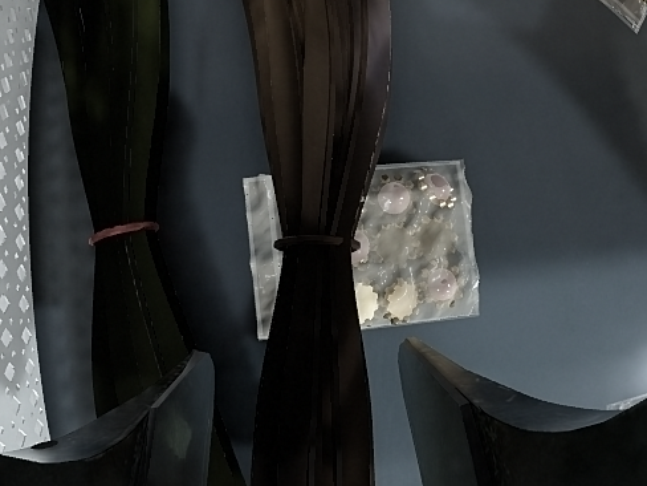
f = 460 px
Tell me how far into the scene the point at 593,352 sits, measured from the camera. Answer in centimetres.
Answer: 16.8 cm
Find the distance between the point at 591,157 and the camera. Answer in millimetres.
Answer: 177 mm
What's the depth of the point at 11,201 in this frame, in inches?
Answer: 5.8 in
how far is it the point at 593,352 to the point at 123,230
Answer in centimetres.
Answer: 18.9 cm
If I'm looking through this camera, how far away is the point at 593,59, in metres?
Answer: 0.183 m
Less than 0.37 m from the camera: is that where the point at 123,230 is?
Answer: yep
